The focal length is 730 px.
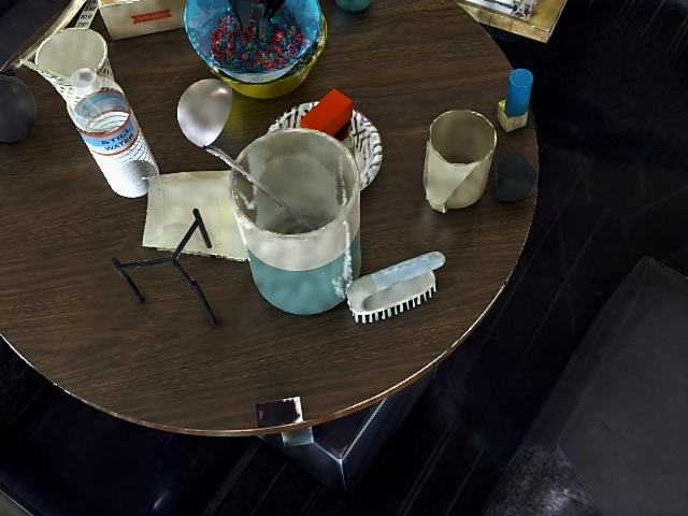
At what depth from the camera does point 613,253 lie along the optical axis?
202.1 centimetres

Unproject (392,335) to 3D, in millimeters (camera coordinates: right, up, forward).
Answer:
(57, -90, 839)

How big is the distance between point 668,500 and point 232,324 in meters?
0.984

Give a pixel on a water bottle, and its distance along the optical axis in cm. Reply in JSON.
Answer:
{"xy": [114, 139], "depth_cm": 82.1}

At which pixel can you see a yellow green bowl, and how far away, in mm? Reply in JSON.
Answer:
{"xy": [288, 83], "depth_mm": 948}

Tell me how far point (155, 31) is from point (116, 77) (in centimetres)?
9.5

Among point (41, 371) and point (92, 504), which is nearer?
point (41, 371)

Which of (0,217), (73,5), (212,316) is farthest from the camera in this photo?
(73,5)

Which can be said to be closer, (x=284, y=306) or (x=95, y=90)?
(x=95, y=90)

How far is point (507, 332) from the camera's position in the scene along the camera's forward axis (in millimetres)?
1922

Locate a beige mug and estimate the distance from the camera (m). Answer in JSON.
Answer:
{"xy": [450, 144], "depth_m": 0.913}

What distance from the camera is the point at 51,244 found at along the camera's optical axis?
90.6cm

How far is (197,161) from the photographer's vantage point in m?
0.956

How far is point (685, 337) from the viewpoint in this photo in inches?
60.16

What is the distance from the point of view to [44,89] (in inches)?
40.10

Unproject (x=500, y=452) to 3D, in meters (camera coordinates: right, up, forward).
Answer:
(0.384, -0.477, 1.783)

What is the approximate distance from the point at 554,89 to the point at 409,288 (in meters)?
1.658

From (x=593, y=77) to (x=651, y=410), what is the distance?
4.034ft

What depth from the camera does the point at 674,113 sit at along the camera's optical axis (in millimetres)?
2231

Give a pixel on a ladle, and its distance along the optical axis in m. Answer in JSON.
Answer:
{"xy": [212, 102], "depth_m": 0.658}

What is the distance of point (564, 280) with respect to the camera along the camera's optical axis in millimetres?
1987

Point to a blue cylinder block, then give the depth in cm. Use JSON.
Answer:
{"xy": [515, 103], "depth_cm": 91.1}

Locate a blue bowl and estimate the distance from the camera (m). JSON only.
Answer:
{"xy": [203, 23], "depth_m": 0.970}
